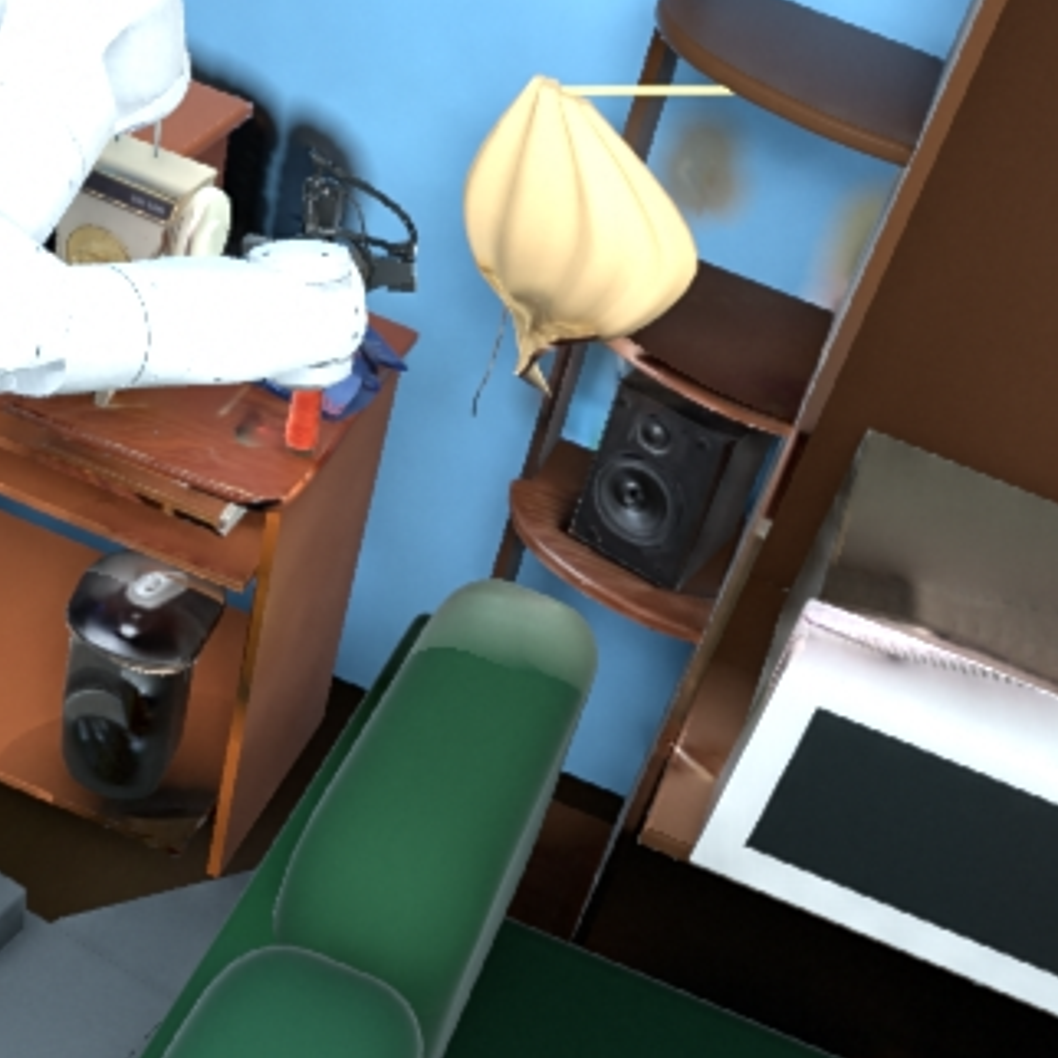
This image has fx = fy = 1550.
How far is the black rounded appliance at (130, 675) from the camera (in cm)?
196.5
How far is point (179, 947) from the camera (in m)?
2.02
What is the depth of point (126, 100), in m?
1.09
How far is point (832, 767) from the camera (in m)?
1.56
